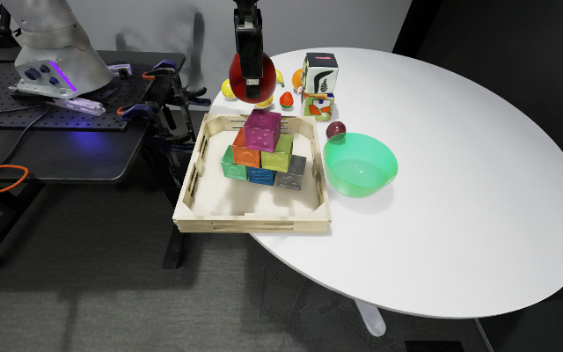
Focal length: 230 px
please estimate depth for the green bowl at column 369, row 171
I need it in cm. Answer in JSON. -> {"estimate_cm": 54.4}
is the pink block at column 257, row 129 closer than 90 cm to the camera
Answer in JSON. -> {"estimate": true}
Relative to the camera, is the gray block at column 287, row 180 nearer than the printed cube at column 317, row 82? Answer in JSON. -> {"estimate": true}
Is the separation between the spot at pixel column 491, row 135 and the camera under 100 cm? Answer in JSON. -> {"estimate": true}
